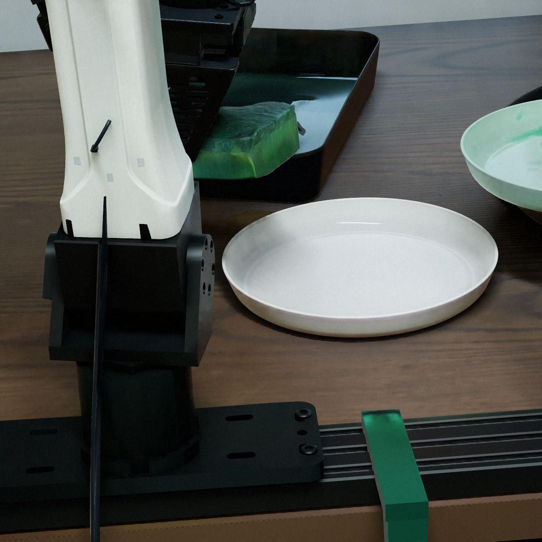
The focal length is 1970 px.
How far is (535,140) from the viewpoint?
135.7 centimetres

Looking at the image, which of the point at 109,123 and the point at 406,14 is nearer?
the point at 109,123

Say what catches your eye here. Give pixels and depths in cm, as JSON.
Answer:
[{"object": "white plate", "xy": [427, 278], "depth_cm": 132.4}]

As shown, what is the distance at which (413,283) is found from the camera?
1.319 m

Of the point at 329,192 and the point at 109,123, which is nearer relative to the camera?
the point at 109,123

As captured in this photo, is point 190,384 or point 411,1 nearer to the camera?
point 190,384

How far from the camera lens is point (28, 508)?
1.072 metres

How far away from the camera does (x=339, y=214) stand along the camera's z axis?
140.3 cm

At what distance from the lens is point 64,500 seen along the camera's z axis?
42.19 inches

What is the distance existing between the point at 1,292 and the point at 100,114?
1.288 ft

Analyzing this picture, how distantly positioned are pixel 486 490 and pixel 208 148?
11.46 inches

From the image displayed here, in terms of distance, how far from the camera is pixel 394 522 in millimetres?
1040

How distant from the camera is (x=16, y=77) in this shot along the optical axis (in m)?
1.731

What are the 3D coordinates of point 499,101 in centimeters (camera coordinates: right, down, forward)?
(18.8, -13.9, 162.1)

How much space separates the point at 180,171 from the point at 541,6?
33.73 inches

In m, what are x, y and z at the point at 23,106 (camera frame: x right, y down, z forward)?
(-0.209, -0.139, 1.667)

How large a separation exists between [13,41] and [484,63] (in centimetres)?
42.9

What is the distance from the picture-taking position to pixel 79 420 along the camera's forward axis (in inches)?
44.02
